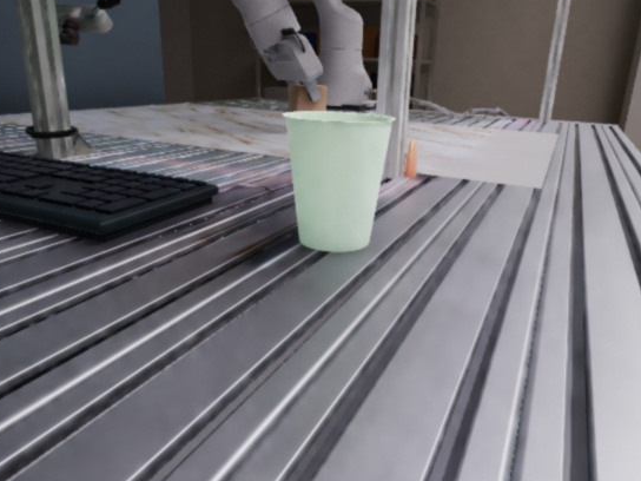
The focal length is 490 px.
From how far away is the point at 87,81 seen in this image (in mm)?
1252

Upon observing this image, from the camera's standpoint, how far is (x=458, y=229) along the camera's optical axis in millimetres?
397

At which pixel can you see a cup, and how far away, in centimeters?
(341, 204), 32.4 centimeters

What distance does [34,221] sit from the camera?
36.8 centimetres

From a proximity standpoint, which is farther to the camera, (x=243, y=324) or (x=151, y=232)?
(x=151, y=232)

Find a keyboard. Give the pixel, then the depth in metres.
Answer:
(132, 202), 0.370 metres

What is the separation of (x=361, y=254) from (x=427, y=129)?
31.21 inches

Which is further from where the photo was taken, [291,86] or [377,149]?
[291,86]

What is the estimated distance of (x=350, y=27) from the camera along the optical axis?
120.8cm

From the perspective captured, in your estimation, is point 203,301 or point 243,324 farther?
point 203,301

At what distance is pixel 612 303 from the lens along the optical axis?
0.275 metres

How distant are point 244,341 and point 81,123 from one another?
2.877ft

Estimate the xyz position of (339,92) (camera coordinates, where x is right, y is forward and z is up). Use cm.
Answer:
(5.1, 125.0, 38.2)

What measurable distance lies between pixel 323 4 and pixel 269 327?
1149 millimetres

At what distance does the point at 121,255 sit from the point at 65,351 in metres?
0.112

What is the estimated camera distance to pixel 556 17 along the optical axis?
1.228 meters

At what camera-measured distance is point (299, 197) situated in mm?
337

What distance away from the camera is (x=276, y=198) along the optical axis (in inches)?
18.61

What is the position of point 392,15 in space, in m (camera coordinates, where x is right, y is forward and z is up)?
(0.080, 0.527, 0.246)
